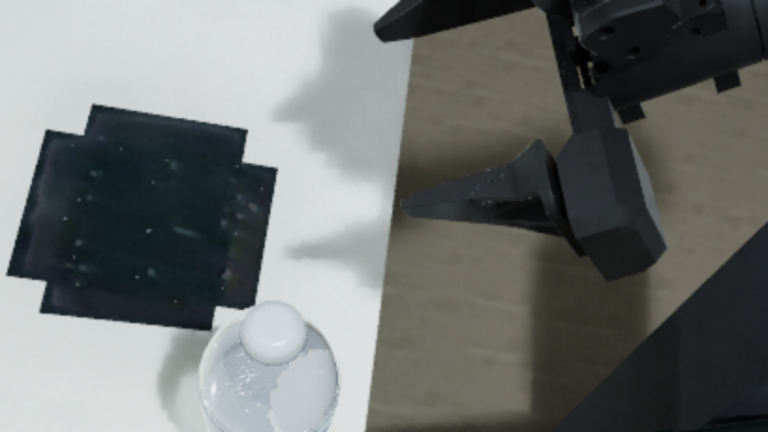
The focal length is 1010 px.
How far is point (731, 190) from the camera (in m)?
1.736
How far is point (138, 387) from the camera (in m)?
0.595
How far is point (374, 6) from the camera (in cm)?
72.8
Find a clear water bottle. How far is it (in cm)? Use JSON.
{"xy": [250, 427], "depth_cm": 44.5}
